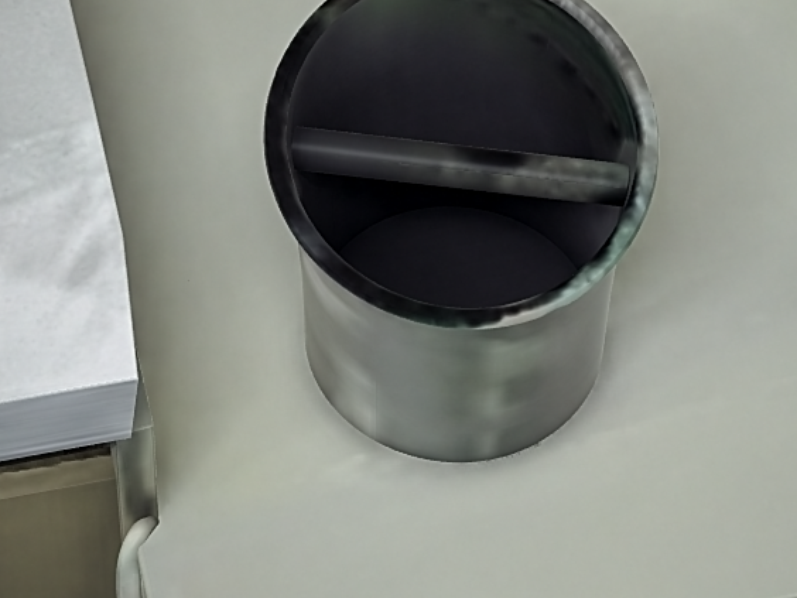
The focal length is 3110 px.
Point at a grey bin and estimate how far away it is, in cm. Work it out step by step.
Location: (426, 149)
Endpoints: (298, 242), (658, 164)
Size in the image = √((658 - 298)² + (242 - 164)²) = 368 px
True size ≈ 16.4 cm
Depth = focal length · true size / size in the image = 3110 · 16.4 / 368 = 138.6 cm
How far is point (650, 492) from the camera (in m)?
1.45
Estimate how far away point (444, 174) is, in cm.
138.1
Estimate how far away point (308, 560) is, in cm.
141.5
